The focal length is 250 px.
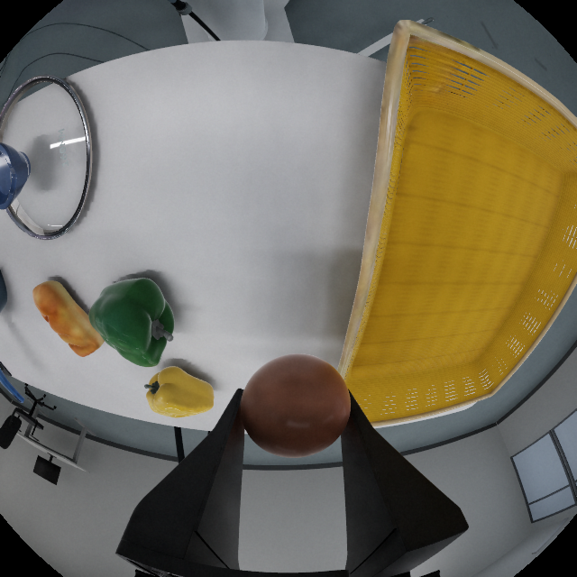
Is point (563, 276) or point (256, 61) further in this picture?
point (563, 276)

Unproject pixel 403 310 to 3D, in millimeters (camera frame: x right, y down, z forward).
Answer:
(125, 24, 255)

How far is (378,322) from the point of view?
0.862 ft

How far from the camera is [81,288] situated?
0.230 metres

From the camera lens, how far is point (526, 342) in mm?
253

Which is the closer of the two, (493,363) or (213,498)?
(213,498)

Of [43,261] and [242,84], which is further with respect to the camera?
[43,261]

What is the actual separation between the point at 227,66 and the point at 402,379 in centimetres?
41.4

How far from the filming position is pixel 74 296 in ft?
0.775

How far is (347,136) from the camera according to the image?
0.163 metres

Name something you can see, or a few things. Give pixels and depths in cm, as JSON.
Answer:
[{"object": "green bell pepper", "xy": [138, 303], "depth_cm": 18.7}, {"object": "yellow basket", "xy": [489, 246], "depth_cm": 20.9}, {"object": "brown egg", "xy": [292, 417], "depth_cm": 7.6}, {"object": "bread roll", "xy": [62, 308], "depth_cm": 20.8}, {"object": "yellow bell pepper", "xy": [163, 392], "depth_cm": 25.3}, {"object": "clear glass pot lid", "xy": [33, 201], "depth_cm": 14.0}]

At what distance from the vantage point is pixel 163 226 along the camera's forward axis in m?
0.198

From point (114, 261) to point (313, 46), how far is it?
0.261 meters

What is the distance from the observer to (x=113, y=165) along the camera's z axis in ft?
0.522

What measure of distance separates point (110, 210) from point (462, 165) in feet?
1.029

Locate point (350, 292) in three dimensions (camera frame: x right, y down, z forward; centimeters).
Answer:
(6.3, 0.4, 25.2)

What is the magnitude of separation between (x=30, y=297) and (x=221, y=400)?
0.351 m

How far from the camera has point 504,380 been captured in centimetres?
28.9
